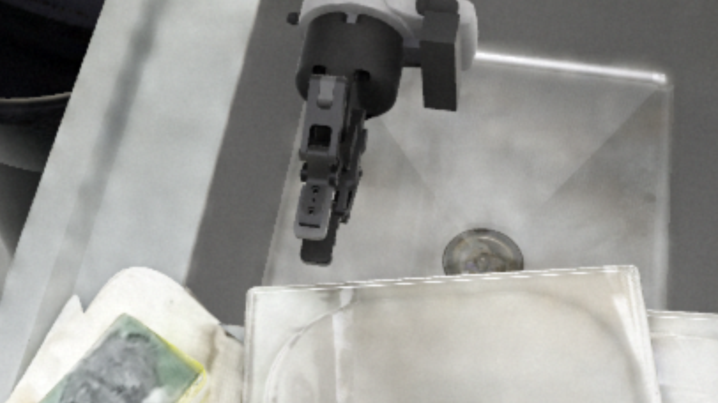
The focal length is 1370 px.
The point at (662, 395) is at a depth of 867 millimeters.
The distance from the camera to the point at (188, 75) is 1059 millimeters.
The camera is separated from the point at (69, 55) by 1950 millimeters.
